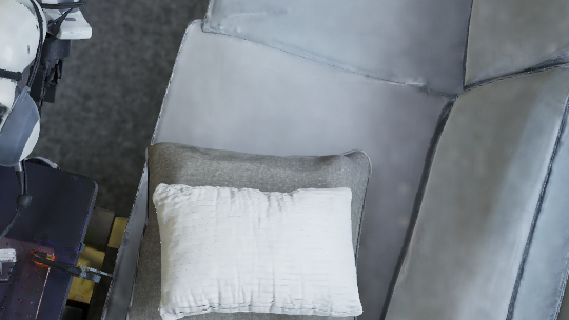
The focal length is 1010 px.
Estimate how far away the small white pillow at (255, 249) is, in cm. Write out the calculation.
Real size ≈ 38.9 cm
Edges: (161, 252), (352, 247)
Size in the image = √((352 - 161)² + (252 - 247)²) = 191 px
Depth = focal length · real size / size in the image = 1010 · 38.9 / 191 = 205.7 cm
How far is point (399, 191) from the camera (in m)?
2.371
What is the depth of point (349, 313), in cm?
207.1
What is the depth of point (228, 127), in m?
2.337
